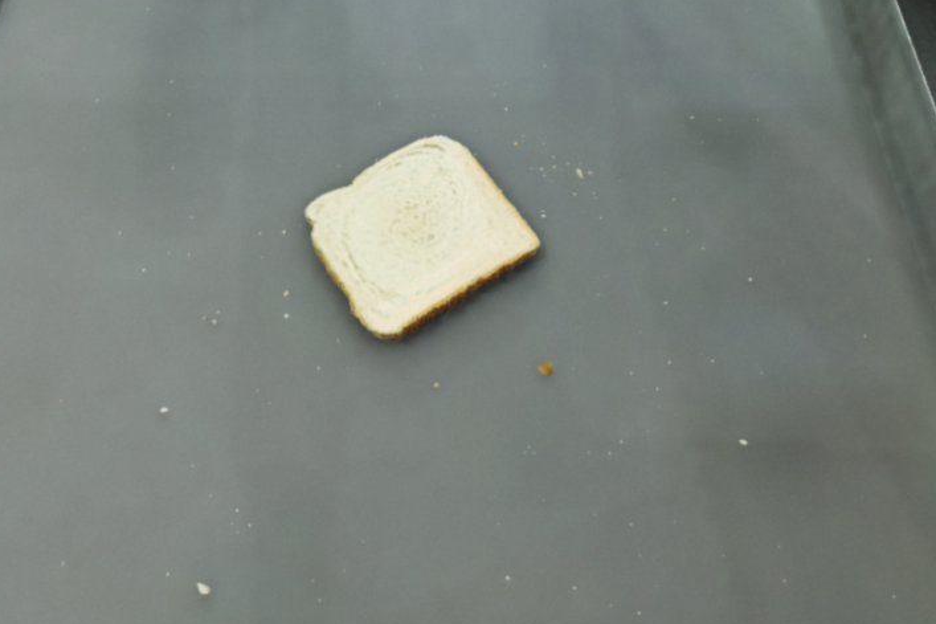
the bread slice at <389, 221> length ... 10 cm
